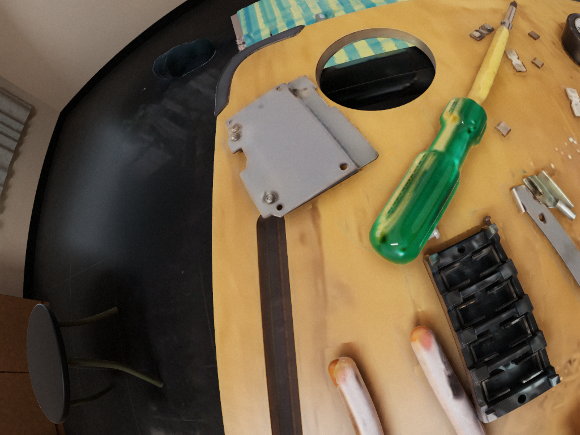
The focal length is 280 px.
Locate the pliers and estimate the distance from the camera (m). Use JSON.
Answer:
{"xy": [465, 413], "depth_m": 0.079}

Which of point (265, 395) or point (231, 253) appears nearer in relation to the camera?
point (265, 395)

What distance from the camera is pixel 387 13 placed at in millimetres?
169

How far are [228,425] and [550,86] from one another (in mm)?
285

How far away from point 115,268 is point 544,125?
158.2 cm

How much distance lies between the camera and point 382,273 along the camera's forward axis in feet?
0.411

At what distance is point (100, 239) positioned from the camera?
1377mm

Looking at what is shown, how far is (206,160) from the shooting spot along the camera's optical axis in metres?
1.177

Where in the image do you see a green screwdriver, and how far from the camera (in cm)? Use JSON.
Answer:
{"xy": [430, 175], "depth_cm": 10.4}

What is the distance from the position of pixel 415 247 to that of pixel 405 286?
0.082 feet

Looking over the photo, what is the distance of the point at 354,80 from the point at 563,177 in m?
0.154

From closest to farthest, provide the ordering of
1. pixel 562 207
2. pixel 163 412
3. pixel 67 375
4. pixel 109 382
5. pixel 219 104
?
pixel 562 207, pixel 219 104, pixel 67 375, pixel 163 412, pixel 109 382

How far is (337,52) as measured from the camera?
1.047 m

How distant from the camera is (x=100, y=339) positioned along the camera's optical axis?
1.176 m

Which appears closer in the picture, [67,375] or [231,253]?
[231,253]

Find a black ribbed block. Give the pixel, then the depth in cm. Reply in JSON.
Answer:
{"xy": [484, 267], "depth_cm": 10.2}

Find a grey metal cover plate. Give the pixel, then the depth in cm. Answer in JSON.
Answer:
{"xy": [310, 157], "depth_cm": 14.9}

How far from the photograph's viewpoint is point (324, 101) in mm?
163

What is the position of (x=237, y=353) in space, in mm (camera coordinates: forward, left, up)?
(141, 29, -75)

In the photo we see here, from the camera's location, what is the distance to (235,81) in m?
0.206

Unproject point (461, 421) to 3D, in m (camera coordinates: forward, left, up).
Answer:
(0.078, -0.070, -0.083)
